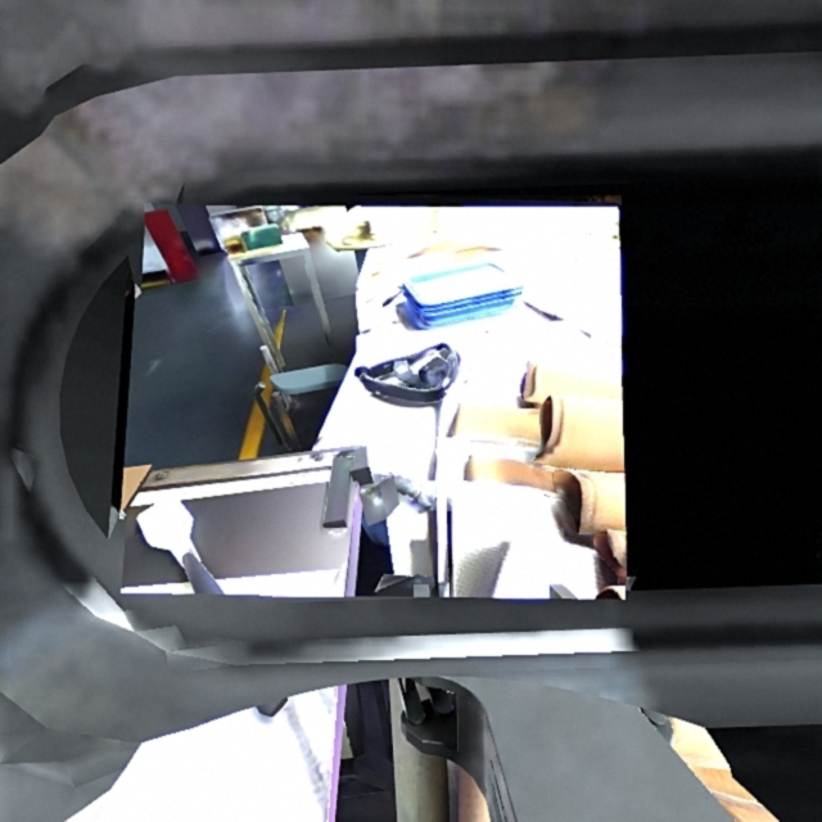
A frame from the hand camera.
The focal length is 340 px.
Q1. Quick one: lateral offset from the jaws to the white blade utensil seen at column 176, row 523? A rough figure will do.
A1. Estimate: 27cm left.

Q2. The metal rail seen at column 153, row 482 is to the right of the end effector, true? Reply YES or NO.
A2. NO.

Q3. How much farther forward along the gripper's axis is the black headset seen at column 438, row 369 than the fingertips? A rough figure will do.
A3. Still 36cm.

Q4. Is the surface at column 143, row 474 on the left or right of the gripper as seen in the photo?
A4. From what I can see, left.

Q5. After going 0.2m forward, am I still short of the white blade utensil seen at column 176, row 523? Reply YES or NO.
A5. NO.

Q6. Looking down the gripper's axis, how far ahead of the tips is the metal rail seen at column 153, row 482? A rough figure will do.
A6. Around 19cm forward.

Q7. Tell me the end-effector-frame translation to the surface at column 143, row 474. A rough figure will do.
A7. Move the gripper 35cm left, 5cm up and 19cm forward.

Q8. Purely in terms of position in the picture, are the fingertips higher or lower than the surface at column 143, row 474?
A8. In the picture, the fingertips appear lower than the surface at column 143, row 474.

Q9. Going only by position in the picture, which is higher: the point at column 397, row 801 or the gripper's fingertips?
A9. In the picture, the gripper's fingertips appear higher than the point at column 397, row 801.

